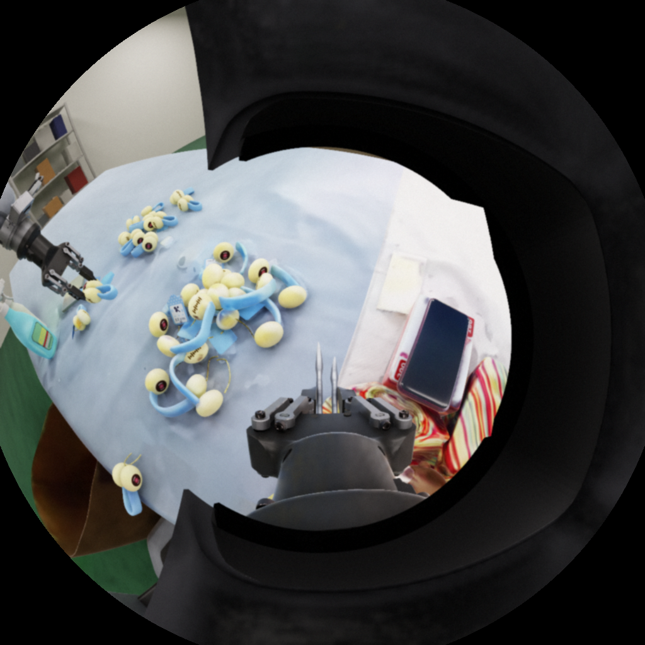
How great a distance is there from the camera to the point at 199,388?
11.71 inches

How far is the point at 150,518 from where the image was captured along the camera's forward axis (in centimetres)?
52.5

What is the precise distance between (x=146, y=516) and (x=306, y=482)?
104.6 cm

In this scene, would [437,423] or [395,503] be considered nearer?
[395,503]

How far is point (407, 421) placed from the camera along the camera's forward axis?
11.2 cm

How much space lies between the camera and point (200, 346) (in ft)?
1.05

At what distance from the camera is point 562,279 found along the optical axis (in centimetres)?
1.2

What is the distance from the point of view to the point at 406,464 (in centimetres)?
10.9

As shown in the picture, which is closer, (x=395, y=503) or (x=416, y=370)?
(x=395, y=503)

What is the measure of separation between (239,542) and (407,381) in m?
0.28

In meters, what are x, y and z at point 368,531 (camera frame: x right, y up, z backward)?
(0.003, -0.014, -0.012)

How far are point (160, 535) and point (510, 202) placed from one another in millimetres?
991

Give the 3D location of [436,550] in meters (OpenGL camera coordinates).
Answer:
(0.008, -0.017, -0.010)

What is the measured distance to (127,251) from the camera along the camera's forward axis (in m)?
0.49

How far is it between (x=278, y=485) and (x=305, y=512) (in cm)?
4.1

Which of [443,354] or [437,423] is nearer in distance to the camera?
[437,423]

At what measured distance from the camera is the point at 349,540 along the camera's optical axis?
11mm
